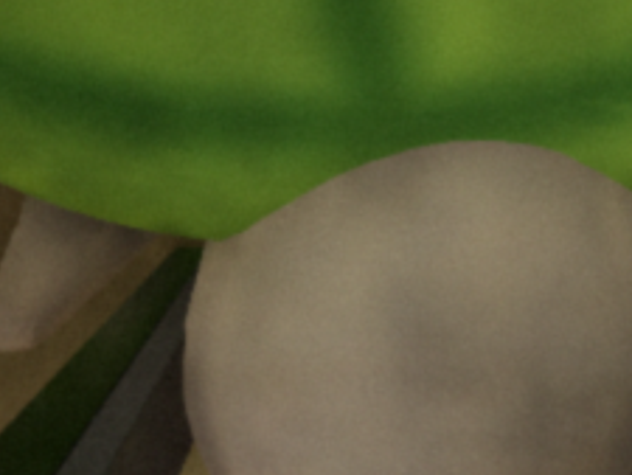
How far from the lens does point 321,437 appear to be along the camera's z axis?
5.0 centimetres

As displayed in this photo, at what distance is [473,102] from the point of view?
0.05 meters

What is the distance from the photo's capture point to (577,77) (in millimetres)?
54

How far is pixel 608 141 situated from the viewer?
5.5 centimetres

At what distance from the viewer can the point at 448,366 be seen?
0.157ft

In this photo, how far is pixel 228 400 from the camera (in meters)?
0.05

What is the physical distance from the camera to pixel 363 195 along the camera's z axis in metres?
0.05

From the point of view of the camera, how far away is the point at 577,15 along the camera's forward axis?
0.05 m
